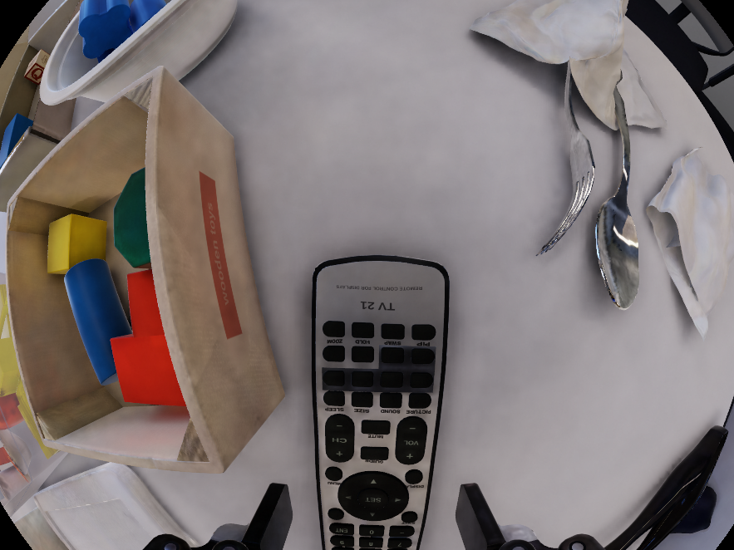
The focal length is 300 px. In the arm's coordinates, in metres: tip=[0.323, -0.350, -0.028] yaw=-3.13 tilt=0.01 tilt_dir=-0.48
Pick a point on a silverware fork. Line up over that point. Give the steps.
Silverware fork: pixel (582, 169)
Spot straight below the gripper: (374, 469)
Offset right in the picture ~ 0.100 m
Offset up in the picture ~ 0.146 m
Picture right, in the arm's axes = (cos(yaw), sin(yaw)) = (cos(-3.13), sin(-3.13)) = (-1.000, -0.012)
Picture up, in the arm's axes = (-sin(yaw), cos(yaw)) = (0.012, -1.000)
Move = offset right * picture right + offset up * picture up = 0.100 * (-1.000, -0.012) + 0.146 * (0.012, -1.000) = (-0.098, -0.147) m
Target = tip + move = (0.323, -0.350) + (-0.098, -0.147) = (0.225, -0.497) m
Length of the move = sqrt((-0.098)**2 + (-0.147)**2) = 0.177 m
Lined up already (within 0.02 m)? 0.177 >= 0.02, so no
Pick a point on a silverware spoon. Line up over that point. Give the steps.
Silverware spoon: pixel (625, 253)
Spot straight below the gripper: (374, 469)
Offset right in the picture ~ 0.134 m
Offset up in the picture ~ 0.107 m
Picture right, in the arm's axes = (cos(yaw), sin(yaw)) = (cos(-3.13), sin(-3.13)) = (-1.000, -0.012)
Picture up, in the arm's axes = (-sin(yaw), cos(yaw)) = (0.012, -1.000)
Move = offset right * picture right + offset up * picture up = 0.134 * (-1.000, -0.012) + 0.107 * (0.012, -1.000) = (-0.133, -0.109) m
Target = tip + move = (0.323, -0.350) + (-0.133, -0.109) = (0.190, -0.459) m
Length of the move = sqrt((-0.133)**2 + (-0.109)**2) = 0.172 m
Lined up already (within 0.02 m)? 0.172 >= 0.02, so no
